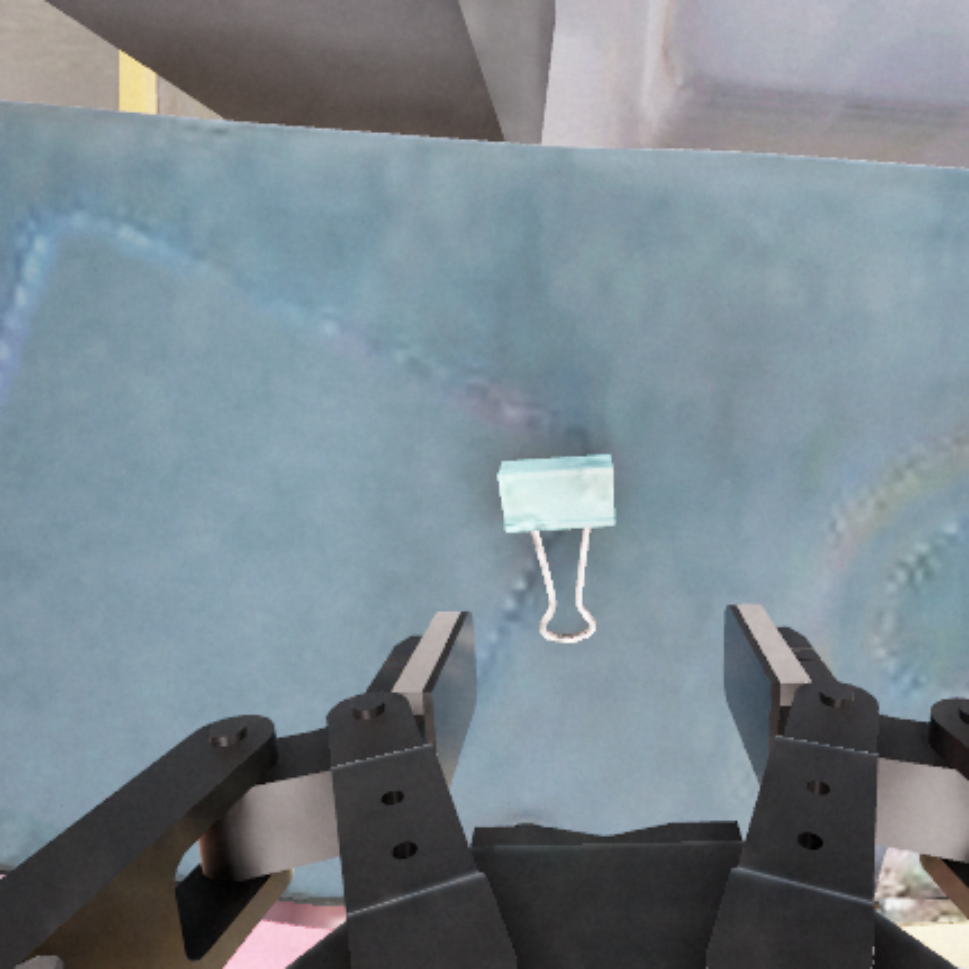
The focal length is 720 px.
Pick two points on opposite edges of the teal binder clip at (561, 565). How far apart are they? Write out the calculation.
Actual size: about 5.6 cm
Opposite edges: (555, 458), (566, 642)
Apparent size = sqrt((566 - 555)^2 + (642 - 458)^2) = 184 px
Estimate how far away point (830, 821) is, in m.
0.07
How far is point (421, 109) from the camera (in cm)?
29.1
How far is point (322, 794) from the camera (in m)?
0.10
